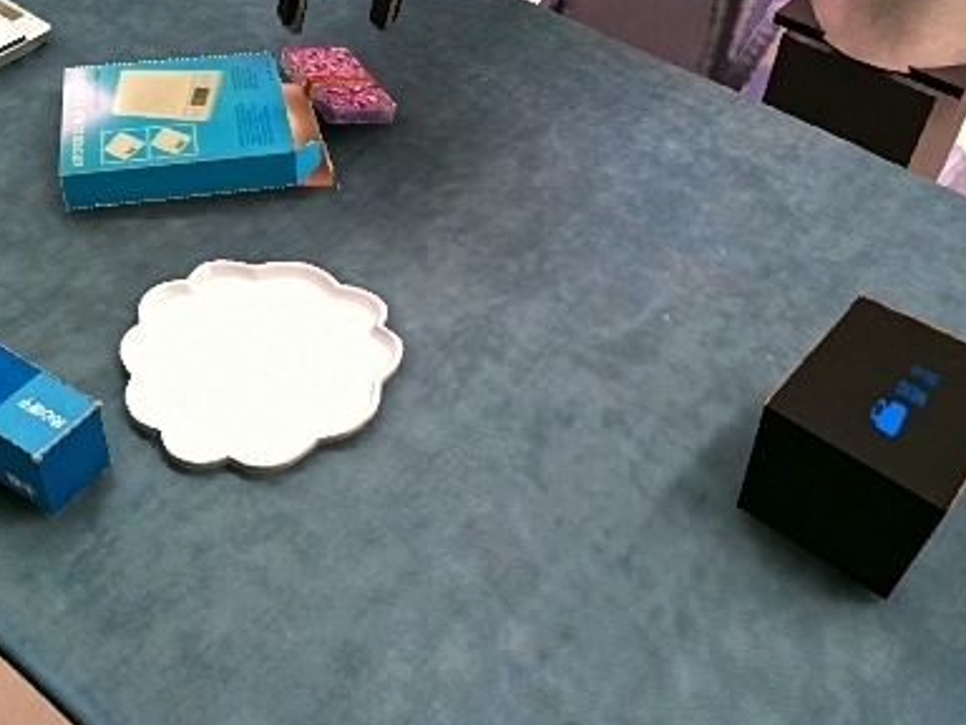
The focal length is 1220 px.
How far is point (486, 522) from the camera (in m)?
0.714
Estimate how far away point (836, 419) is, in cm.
65.3
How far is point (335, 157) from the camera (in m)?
0.939
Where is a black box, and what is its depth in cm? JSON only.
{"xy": [891, 416], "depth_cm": 65.3}
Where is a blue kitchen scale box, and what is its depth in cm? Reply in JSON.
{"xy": [172, 112], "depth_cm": 92.4}
